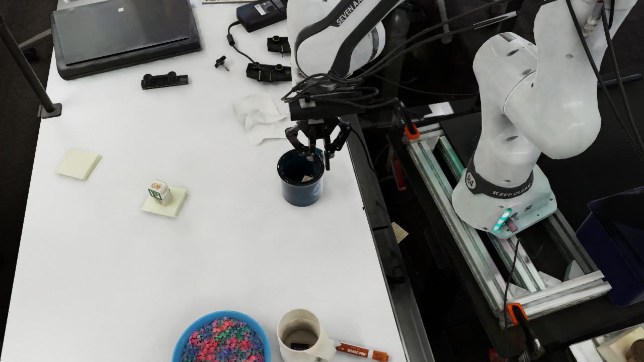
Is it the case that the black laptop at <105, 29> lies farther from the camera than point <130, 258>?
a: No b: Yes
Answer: b: Yes
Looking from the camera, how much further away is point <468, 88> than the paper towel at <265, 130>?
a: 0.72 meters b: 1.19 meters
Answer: b: 1.19 meters
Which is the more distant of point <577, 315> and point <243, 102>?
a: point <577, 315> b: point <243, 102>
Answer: b: point <243, 102>
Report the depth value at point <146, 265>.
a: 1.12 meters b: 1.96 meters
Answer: a: 1.12 meters
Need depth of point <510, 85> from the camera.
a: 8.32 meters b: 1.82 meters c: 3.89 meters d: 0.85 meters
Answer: d: 0.85 meters
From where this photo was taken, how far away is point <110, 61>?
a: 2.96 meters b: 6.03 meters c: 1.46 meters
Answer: c: 1.46 meters
